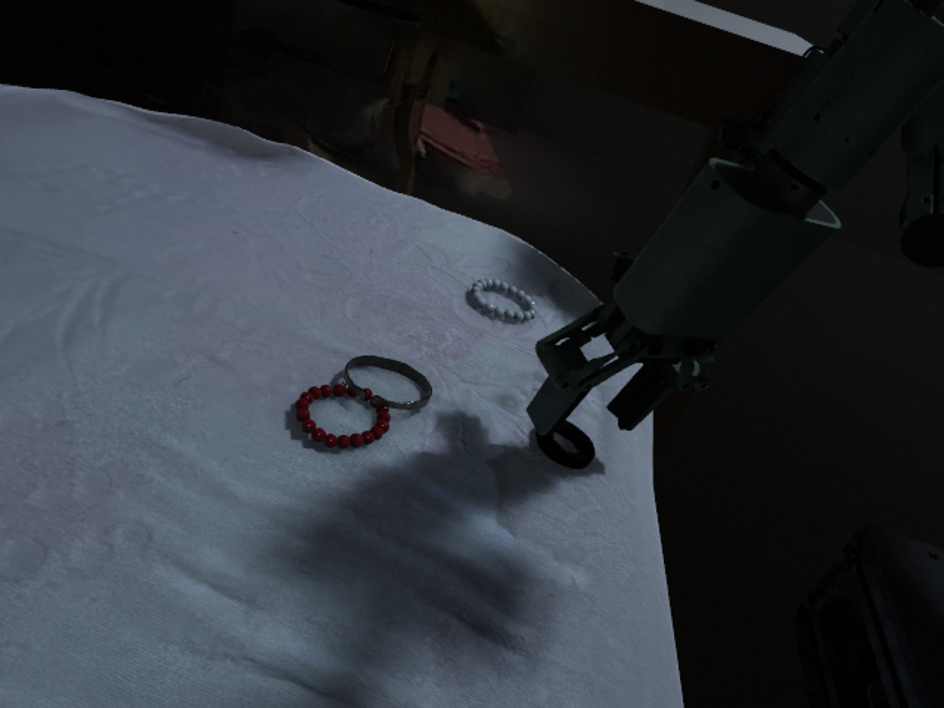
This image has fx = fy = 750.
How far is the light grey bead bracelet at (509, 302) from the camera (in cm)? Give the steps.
True size ≈ 6.4 cm
Edges: (472, 287), (536, 313)
Size in pixels = √((536 − 472)² + (313 − 287)²) = 69 px
Depth = focal length × true size / size in pixels = 750 × 6.4 / 69 = 69.6 cm
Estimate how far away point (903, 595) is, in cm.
61.3
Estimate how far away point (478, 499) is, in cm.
46.4
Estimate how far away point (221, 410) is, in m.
0.46
